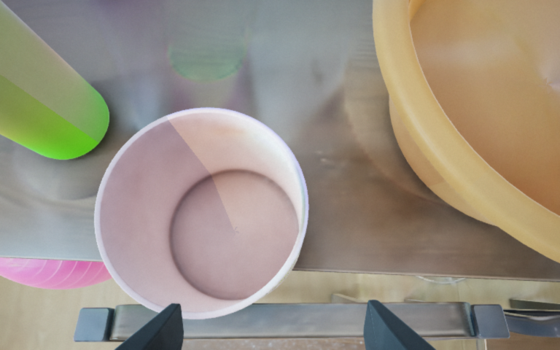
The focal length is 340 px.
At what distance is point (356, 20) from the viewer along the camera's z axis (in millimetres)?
339

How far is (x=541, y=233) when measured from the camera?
0.164 m

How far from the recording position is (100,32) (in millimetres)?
334

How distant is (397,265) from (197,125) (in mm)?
195

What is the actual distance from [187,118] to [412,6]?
19.7 cm

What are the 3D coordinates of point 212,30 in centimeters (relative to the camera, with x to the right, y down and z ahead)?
(-6.6, -14.1, 33.5)

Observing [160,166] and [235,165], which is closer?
[160,166]

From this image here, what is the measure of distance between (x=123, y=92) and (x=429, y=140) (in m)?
0.270

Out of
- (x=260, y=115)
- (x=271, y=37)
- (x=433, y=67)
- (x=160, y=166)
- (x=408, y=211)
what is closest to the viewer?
(x=160, y=166)

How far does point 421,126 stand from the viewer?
0.179 metres

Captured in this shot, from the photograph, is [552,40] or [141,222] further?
[552,40]

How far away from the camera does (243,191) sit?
28.8cm

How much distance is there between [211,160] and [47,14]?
0.247 m

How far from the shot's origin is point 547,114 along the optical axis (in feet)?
0.842

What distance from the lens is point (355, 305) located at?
281mm

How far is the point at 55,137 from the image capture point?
0.257m

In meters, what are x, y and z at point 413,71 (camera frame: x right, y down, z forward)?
(0.073, -0.056, 0.186)
